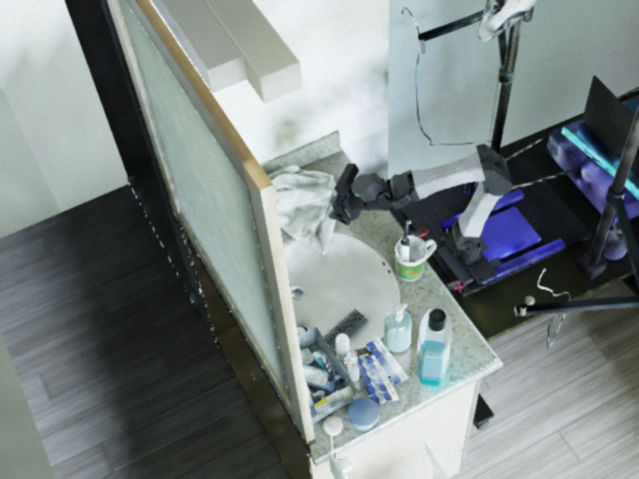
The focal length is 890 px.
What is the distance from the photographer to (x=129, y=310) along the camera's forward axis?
3499mm

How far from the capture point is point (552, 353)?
10.796 ft

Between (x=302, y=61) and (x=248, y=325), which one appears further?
(x=302, y=61)

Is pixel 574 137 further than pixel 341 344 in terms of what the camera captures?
Yes

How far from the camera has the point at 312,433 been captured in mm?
2154

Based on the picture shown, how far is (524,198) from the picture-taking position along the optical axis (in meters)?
2.81

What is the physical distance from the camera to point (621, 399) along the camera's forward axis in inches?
124.83

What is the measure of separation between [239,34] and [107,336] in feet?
7.25

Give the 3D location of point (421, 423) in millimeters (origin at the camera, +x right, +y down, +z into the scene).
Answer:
(289, 520, 2522)

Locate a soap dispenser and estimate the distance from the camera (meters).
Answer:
(395, 321), 2.311 meters

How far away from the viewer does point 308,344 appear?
2.43m

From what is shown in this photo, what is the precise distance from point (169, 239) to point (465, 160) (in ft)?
5.47

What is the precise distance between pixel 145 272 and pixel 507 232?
5.116 feet

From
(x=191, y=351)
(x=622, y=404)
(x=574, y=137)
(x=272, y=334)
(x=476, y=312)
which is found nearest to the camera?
(x=272, y=334)

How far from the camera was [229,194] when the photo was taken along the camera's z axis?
66.91 inches

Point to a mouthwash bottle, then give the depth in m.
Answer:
(431, 364), 2.259 m

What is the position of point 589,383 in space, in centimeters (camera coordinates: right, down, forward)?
(97.1, 51.9, 321.3)

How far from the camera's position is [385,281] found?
2629 mm

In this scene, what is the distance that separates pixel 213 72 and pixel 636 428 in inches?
90.60
